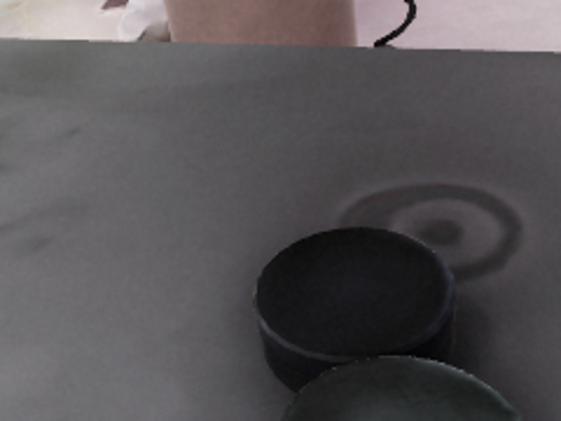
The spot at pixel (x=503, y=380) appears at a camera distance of 12.0 centimetres.
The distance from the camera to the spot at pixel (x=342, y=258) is 13.1 centimetres.
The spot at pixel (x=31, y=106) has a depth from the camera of 24.2 centimetres.
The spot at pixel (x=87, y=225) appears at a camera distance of 17.4 centimetres.
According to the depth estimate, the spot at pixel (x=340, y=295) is 12.3 centimetres from the camera.
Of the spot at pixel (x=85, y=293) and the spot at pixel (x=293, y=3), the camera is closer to the spot at pixel (x=85, y=293).
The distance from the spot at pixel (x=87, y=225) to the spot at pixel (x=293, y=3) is 38.5 centimetres.
